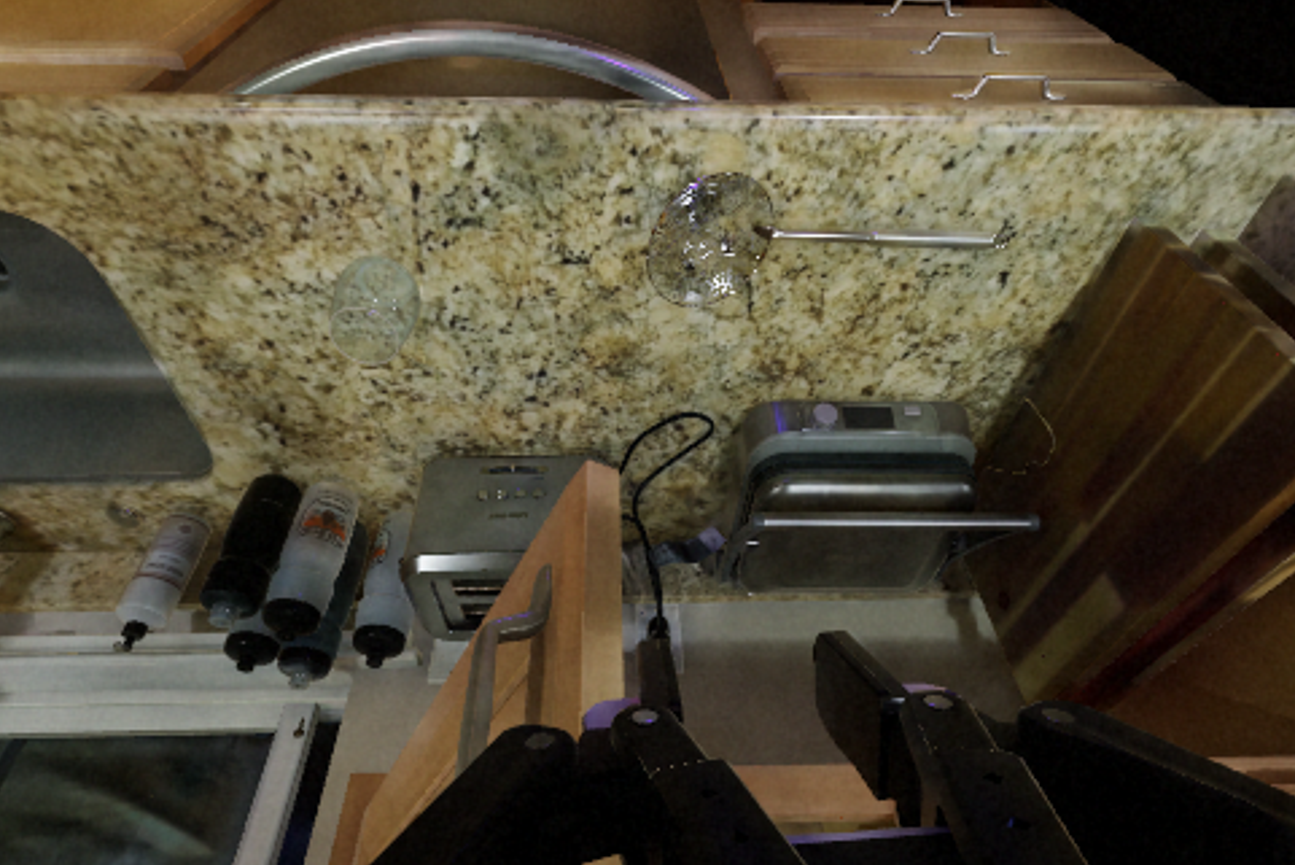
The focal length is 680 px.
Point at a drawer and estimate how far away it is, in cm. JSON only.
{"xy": [938, 60], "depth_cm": 81.0}
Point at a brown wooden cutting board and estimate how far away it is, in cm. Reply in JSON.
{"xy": [1167, 400], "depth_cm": 66.7}
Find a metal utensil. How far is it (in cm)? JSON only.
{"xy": [809, 235], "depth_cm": 69.4}
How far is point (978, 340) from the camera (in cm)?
82.2
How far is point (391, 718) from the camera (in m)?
0.922
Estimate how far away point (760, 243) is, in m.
0.707
